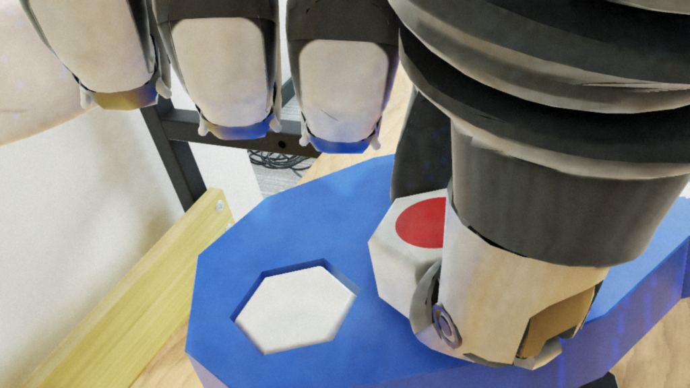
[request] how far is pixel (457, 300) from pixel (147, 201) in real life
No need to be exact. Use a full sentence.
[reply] A string stretched from pixel (147, 201) to pixel (457, 300) would measure 61 centimeters.
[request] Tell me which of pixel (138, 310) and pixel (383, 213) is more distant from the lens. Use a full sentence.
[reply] Of the pair pixel (138, 310) and pixel (383, 213), the one farther out is pixel (138, 310).
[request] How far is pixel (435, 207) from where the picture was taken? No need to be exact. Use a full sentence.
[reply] Pixel (435, 207) lies at roughly 11 centimeters from the camera.
